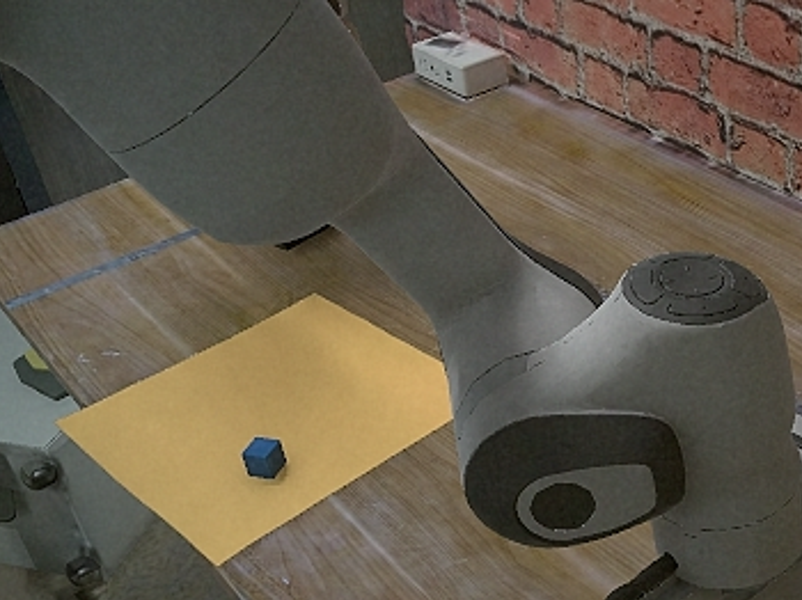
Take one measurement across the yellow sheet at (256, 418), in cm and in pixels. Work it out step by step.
True span ≈ 29.9 cm
Endpoints: (135, 495), (391, 334)
Span in the image = √((391 - 135)² + (495 - 334)²) = 302 px
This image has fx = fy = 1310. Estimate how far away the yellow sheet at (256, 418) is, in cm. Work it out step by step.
Distance = focal length × true span / span in the image = 1310 × 29.9 / 302 = 129.7 cm
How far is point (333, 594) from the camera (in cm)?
102.8
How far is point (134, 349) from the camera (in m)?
1.365
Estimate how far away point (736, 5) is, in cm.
139.3
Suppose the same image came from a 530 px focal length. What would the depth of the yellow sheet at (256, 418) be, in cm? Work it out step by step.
Distance = focal length × true span / span in the image = 530 × 29.9 / 302 = 52.5 cm
